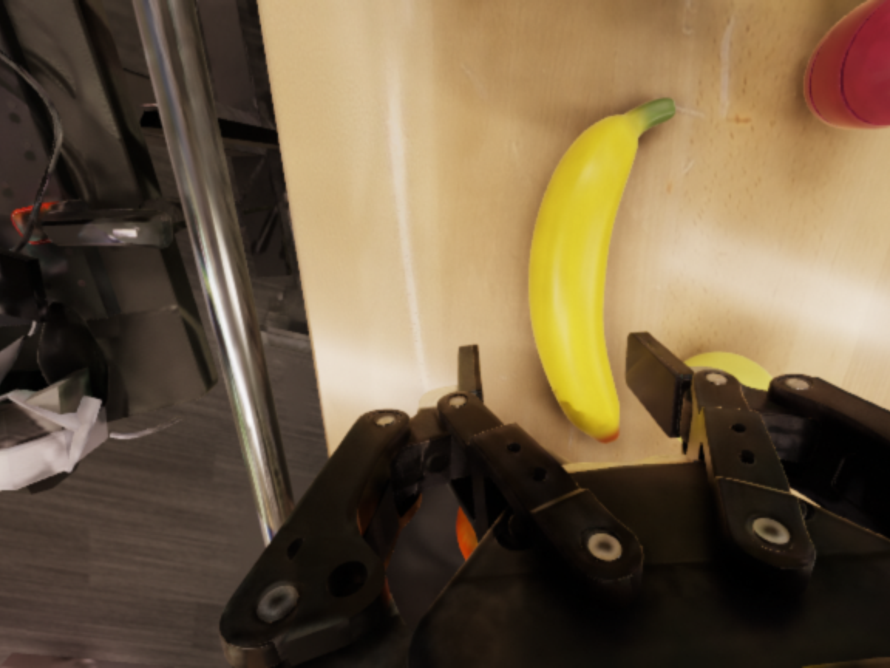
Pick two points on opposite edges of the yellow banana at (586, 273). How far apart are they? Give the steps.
Physical size ≈ 14.5 cm
Edge pixels: (563, 411), (614, 115)
Size in the image = √((614 - 563)² + (411 - 115)²) = 300 px
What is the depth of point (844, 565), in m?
0.065
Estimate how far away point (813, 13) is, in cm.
19.6
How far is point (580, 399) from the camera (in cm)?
22.3
